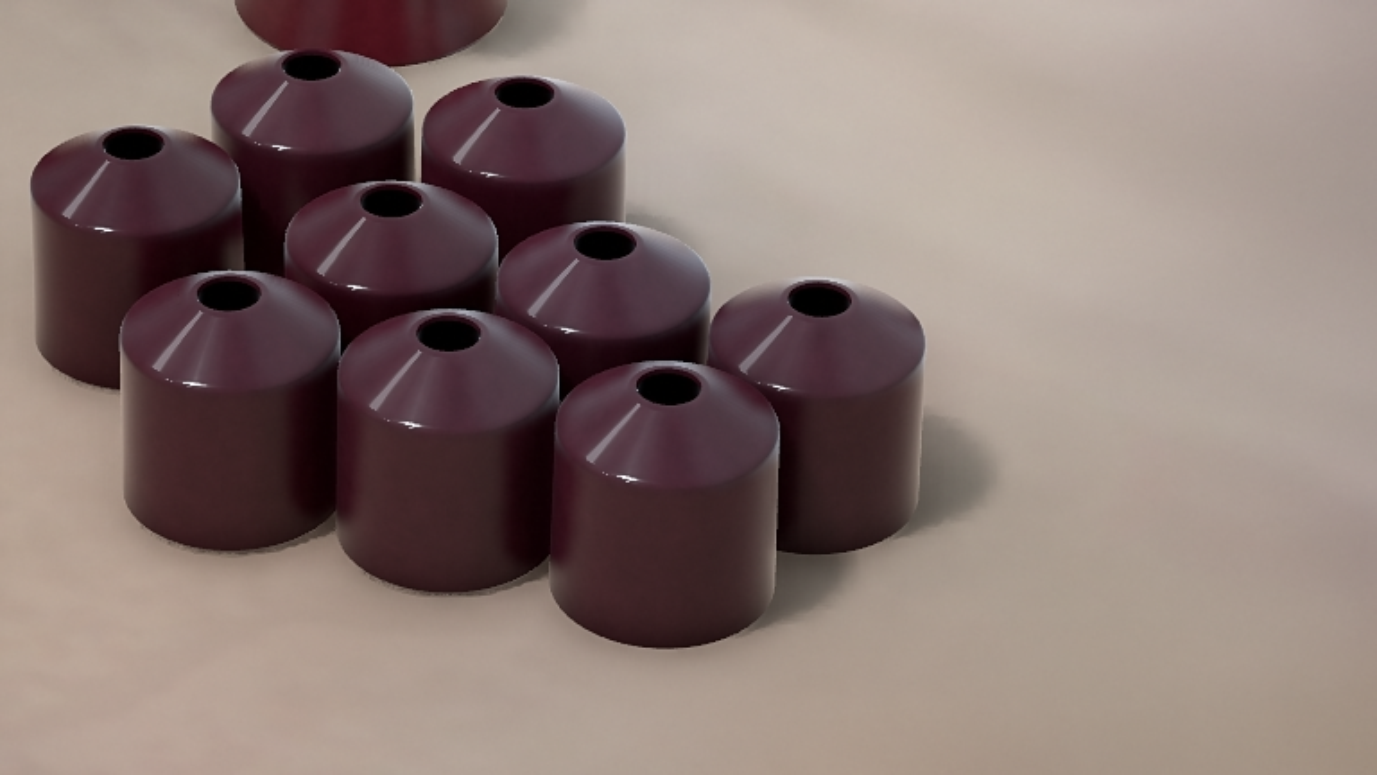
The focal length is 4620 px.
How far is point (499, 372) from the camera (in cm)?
60.7
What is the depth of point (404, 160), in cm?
66.8
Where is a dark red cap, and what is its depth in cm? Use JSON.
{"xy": [228, 381], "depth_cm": 60.8}
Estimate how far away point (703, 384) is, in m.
0.603
